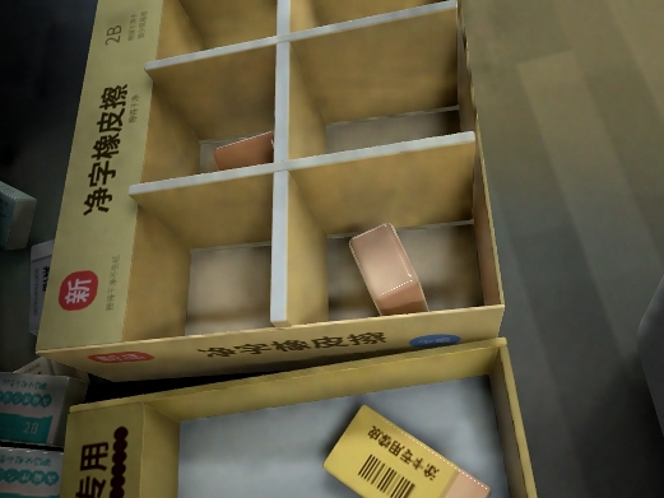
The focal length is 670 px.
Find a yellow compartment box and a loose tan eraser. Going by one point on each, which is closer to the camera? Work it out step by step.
Yellow compartment box: pixel (309, 206), depth ≈ 24.9 cm
Loose tan eraser: pixel (375, 250), depth ≈ 21.5 cm
Depths: 21.5 < 24.9
Closer to the camera: loose tan eraser
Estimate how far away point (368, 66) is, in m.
0.264
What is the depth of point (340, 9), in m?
0.315
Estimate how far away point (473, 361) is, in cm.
22.9
